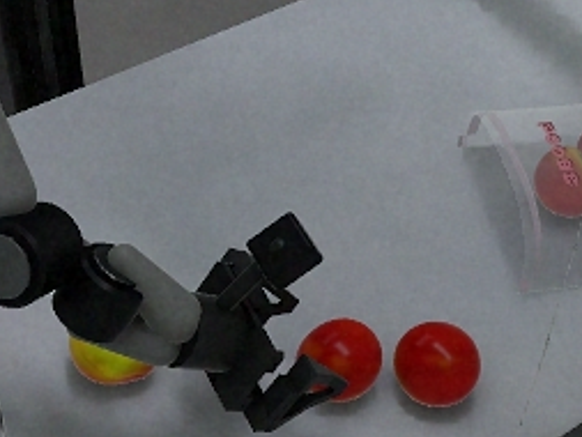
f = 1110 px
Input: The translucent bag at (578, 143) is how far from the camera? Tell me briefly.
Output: Roughly 104cm from the viewpoint.
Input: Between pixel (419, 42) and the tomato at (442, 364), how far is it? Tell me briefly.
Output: approx 50cm
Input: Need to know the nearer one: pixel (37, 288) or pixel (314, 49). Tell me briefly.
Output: The nearer one is pixel (37, 288).
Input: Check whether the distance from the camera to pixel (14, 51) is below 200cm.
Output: Yes.
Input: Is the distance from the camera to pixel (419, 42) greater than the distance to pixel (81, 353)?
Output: Yes.
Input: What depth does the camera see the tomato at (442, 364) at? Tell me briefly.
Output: I'd say 89cm.
